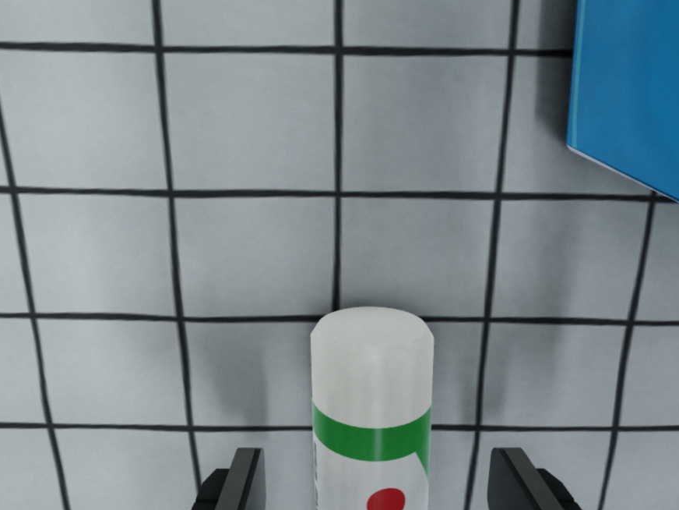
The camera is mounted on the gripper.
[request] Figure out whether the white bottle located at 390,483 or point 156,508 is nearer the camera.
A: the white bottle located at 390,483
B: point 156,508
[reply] A
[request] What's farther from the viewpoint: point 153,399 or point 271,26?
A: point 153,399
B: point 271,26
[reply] A
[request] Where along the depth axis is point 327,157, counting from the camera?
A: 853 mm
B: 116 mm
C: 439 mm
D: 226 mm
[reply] B
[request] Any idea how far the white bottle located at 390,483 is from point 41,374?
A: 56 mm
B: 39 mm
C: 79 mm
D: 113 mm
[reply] D
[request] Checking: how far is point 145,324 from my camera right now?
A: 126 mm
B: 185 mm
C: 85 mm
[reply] A
